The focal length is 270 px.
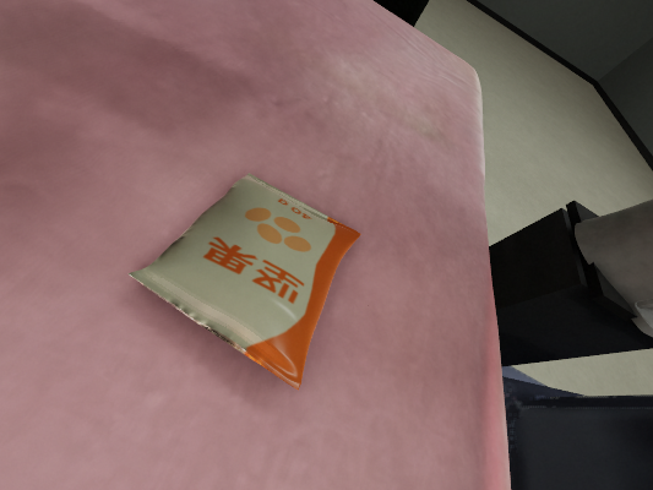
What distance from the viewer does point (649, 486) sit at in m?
0.262

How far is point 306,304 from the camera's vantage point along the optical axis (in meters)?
0.141

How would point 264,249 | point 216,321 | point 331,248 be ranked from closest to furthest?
point 216,321 < point 264,249 < point 331,248

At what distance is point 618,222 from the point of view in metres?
0.355

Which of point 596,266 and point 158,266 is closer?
point 158,266

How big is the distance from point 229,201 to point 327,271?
0.076 metres

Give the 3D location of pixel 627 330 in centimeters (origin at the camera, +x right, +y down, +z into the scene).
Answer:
(35.7, 10.4, 36.7)

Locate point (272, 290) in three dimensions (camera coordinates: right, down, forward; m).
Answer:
(-0.030, 0.023, 0.133)

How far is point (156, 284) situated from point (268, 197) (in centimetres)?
8.9

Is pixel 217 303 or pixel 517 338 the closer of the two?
pixel 217 303

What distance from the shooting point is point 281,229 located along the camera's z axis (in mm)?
165

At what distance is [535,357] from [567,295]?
0.553 feet

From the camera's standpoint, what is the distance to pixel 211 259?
13.1 centimetres

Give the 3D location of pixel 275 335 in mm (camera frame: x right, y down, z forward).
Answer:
(-27, 43, 126)

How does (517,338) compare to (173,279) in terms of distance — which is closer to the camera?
(173,279)

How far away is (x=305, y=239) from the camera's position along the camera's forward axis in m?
0.169

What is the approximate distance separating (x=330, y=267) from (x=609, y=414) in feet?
1.157

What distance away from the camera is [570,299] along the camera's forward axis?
363mm

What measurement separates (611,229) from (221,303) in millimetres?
448

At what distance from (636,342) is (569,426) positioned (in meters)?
0.149

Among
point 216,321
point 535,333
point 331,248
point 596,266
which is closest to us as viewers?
point 216,321

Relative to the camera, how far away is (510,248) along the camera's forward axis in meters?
0.471

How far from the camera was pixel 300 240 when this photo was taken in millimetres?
166
